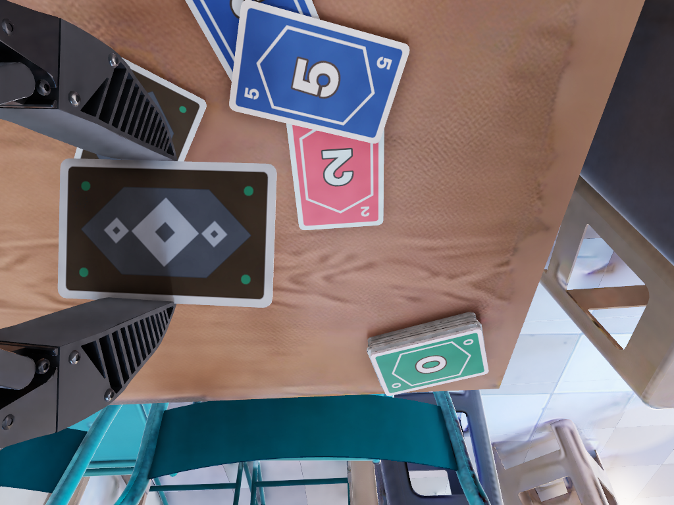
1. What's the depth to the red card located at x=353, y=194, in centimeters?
Roughly 27.5cm
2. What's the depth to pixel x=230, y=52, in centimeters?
Roughly 22.5cm
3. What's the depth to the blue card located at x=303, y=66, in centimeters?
Roughly 22.8cm
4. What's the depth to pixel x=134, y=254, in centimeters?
Roughly 17.2cm
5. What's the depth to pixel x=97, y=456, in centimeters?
Roughly 92.2cm
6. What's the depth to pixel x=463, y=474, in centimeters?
Roughly 48.9cm
